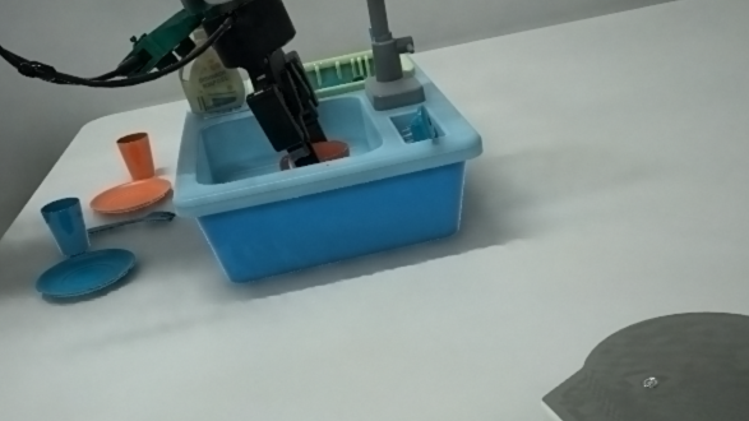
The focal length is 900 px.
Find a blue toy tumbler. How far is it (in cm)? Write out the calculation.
Pixel: (69, 243)
Edges: (58, 199), (72, 254)
Span in the image = √((72 − 58)² + (254 − 199)²) = 57 px
Real span ≈ 6.3 cm
Distance from the camera = focal length × real span ÷ span in the image = 900 × 6.3 ÷ 57 = 99.5 cm
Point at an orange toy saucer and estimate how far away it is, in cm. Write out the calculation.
Pixel: (114, 198)
Edges: (89, 206), (170, 186)
Span in the image = √((170 − 89)² + (206 − 186)²) = 83 px
Real span ≈ 9.7 cm
Distance from the camera = focal length × real span ÷ span in the image = 900 × 9.7 ÷ 83 = 105.2 cm
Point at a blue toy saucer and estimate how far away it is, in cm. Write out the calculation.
Pixel: (106, 265)
Edges: (36, 289), (135, 256)
Span in the image = √((135 − 36)² + (289 − 256)²) = 104 px
Real span ≈ 9.8 cm
Distance from the camera = focal length × real span ÷ span in the image = 900 × 9.8 ÷ 104 = 84.8 cm
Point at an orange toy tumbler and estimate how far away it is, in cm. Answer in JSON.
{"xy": [135, 148], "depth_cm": 112.4}
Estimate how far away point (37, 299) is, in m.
0.870
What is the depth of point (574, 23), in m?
1.485
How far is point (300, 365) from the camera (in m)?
0.670
